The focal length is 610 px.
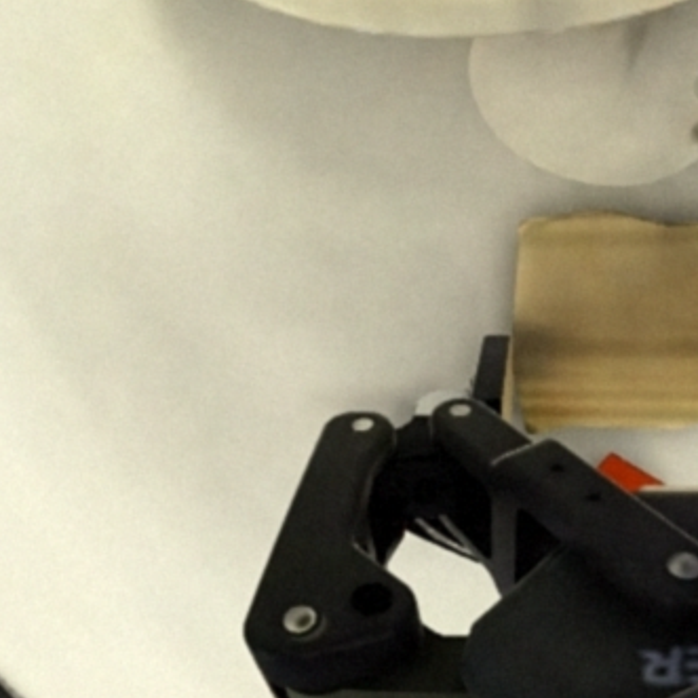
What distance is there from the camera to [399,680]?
7.3 cm

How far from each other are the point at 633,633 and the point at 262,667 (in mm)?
49

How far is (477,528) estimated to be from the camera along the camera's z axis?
117mm

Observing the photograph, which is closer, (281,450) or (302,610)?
(302,610)

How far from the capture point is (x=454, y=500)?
11.8 centimetres

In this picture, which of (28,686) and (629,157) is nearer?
(629,157)

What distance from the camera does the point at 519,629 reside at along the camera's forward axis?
2.75 inches

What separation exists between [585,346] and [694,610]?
0.104m

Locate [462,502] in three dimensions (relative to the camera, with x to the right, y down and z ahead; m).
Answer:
(0.022, 0.031, 0.119)

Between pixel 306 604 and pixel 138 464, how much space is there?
0.176 metres

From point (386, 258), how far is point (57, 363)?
0.140 m

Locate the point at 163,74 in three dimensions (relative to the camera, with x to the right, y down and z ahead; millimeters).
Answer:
(-59, -79, 165)

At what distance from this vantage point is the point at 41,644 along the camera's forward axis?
1.138 ft

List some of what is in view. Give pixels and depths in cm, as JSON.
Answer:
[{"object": "beige striped slab", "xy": [610, 306], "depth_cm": 15.0}]

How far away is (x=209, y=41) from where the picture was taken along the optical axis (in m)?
0.157

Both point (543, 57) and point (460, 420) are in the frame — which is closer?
point (460, 420)

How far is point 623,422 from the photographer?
0.163 meters

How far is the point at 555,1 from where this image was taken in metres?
0.079
